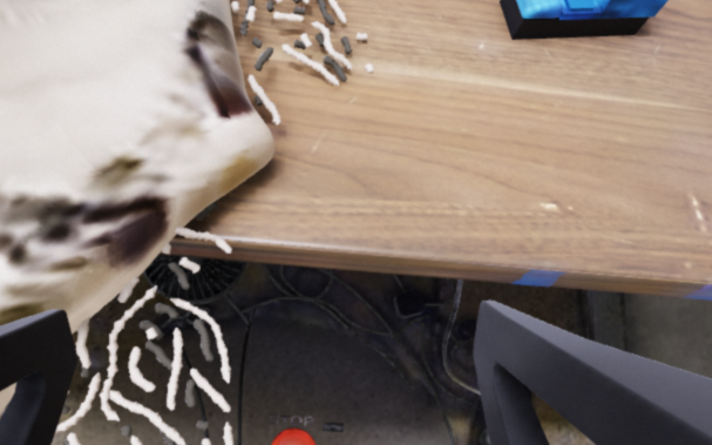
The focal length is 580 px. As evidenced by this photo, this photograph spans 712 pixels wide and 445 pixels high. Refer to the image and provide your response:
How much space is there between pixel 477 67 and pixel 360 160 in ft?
0.315

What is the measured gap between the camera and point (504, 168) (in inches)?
12.46

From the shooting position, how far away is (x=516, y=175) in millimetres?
316

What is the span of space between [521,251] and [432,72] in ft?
0.374

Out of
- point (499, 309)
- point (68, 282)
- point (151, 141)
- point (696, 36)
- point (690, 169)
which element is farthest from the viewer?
point (696, 36)

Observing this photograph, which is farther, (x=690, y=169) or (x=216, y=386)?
(x=216, y=386)

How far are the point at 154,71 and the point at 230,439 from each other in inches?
6.35

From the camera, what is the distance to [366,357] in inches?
45.02

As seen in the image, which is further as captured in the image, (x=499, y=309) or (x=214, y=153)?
(x=214, y=153)

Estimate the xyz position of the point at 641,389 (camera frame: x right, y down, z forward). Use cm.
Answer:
(3.3, 1.9, 6.8)

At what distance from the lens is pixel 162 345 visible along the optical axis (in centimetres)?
108.3

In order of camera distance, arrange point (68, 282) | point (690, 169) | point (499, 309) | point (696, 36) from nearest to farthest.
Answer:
1. point (499, 309)
2. point (68, 282)
3. point (690, 169)
4. point (696, 36)

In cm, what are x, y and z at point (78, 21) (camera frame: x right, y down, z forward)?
(-12.1, -8.7, 25.4)

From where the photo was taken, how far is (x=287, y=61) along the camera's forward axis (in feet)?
1.058

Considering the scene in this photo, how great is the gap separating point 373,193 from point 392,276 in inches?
37.17

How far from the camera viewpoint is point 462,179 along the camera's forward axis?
309 mm

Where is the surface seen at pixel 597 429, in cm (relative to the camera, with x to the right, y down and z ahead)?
(3.1, 2.7, 7.4)

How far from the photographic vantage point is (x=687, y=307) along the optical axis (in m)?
1.083

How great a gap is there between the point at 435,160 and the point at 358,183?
0.147 ft

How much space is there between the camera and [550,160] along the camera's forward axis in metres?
0.324

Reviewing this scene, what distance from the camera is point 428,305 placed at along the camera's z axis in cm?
120.4

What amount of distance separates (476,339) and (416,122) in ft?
0.686

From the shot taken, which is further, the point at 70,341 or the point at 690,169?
the point at 690,169
